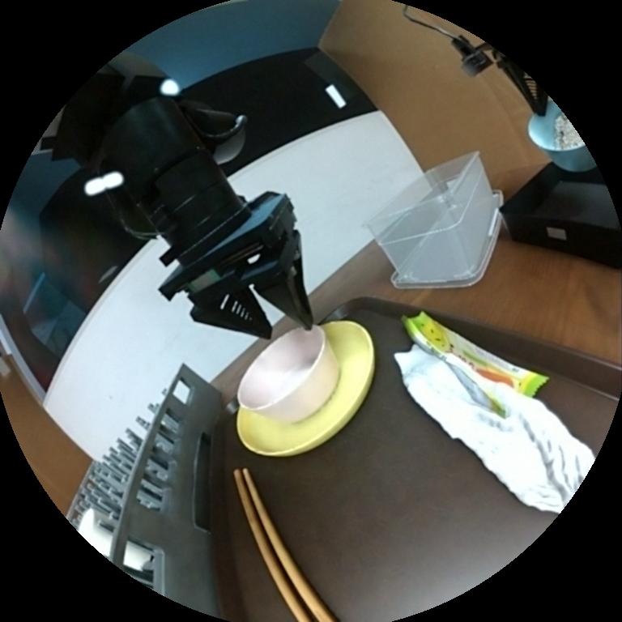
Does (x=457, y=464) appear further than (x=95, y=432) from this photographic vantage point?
No

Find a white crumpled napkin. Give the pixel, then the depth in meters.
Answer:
(436, 389), 0.124 meters

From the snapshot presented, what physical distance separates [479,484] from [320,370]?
15.4 cm

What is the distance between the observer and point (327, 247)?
56.1 centimetres

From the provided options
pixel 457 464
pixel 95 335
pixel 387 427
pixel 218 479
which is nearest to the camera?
pixel 457 464

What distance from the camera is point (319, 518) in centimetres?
10.7

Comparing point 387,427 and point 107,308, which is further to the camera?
point 107,308

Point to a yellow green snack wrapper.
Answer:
[434, 334]

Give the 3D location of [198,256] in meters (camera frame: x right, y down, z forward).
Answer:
(-0.064, -0.031, 0.113)

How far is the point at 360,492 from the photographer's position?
0.368ft

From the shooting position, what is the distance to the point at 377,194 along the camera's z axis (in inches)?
23.07

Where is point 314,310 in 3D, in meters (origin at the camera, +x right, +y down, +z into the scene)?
(0.007, -0.001, 0.446)

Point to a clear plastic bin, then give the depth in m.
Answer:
(448, 200), 0.164 m

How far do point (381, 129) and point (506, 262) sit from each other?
680mm

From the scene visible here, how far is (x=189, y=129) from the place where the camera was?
8.6 cm

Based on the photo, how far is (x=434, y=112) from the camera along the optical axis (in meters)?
0.407

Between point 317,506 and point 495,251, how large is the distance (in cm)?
33.3

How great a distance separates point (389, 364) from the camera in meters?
0.199

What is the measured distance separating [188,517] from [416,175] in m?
0.978

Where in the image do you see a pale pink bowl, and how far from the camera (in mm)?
[277,393], 266 mm

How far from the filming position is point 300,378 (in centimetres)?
26.5
